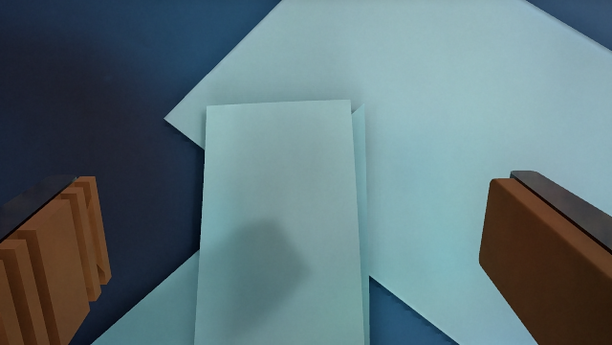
- Tell me the distance from the viewpoint to the light blue paper strip at 296,190.
A) 0.033 m
B) 0.018 m
C) 0.063 m
D) 0.120 m
- D
- Q: distance between point 567,85 and the light blue paper strip at 296,190?
A) 0.065 m
B) 0.092 m
- B
- I'd like the distance from the camera to point 327,130.
A) 0.215 m
B) 0.127 m
C) 0.075 m
- B
- depth check: point 594,88 beyond point 342,199?
A) Yes
B) No
- A
- Does point 412,23 sit beyond the 0.26 m mark from the camera?
A) Yes
B) No
- B
